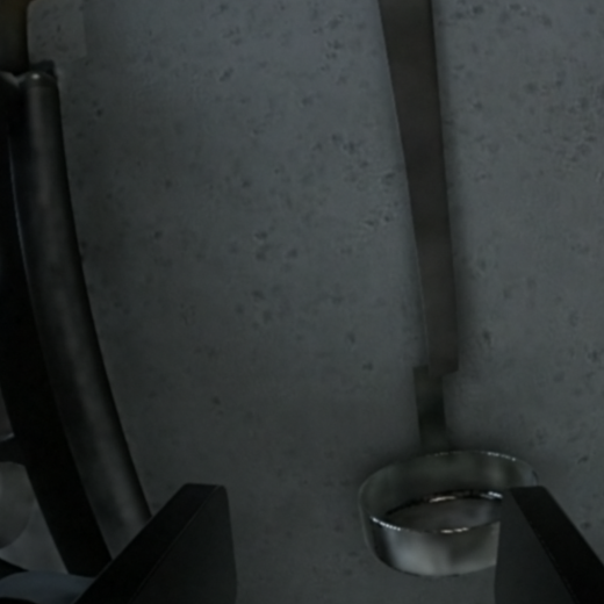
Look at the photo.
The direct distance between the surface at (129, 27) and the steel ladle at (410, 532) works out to 7.9 inches.
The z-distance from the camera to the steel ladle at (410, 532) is 5.5 inches.
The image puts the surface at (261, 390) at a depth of 7.7 inches.
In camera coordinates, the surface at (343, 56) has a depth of 6.9 inches.
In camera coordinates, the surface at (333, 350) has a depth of 7.5 inches.
